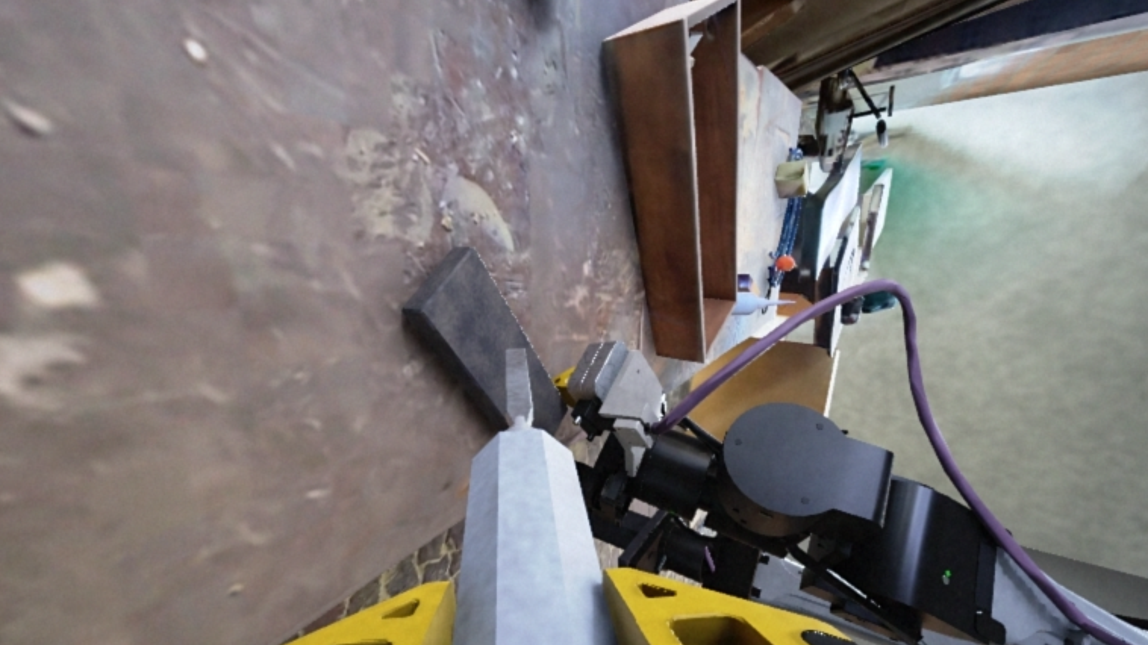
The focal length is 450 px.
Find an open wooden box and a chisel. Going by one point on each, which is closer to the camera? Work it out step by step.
Open wooden box: at (677, 109), depth ≈ 38.1 cm
Chisel: at (529, 570), depth ≈ 8.4 cm
Comparison: 8.4 < 38.1
Answer: chisel
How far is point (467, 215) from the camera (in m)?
0.30
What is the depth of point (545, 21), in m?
0.33
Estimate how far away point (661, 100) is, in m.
0.38
